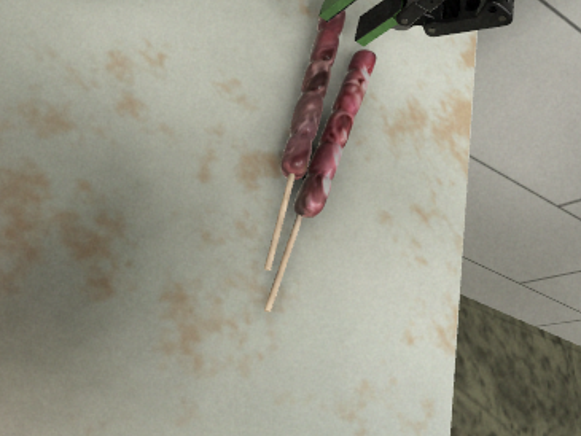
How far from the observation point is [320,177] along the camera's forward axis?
477 millimetres

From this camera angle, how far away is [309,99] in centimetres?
48.4

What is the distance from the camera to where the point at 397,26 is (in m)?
0.486

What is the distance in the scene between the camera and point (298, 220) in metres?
0.475

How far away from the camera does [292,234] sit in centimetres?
46.9

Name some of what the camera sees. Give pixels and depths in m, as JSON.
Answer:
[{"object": "meat skewer", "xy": [320, 48], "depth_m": 0.503}]

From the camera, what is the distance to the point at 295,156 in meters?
0.466

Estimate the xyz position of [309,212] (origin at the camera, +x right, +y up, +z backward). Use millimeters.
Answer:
(13, 4, -471)

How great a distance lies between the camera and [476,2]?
0.470 meters

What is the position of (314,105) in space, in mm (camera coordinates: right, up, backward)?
(16, 76, -484)

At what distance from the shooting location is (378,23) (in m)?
0.484

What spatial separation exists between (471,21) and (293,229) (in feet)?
0.587
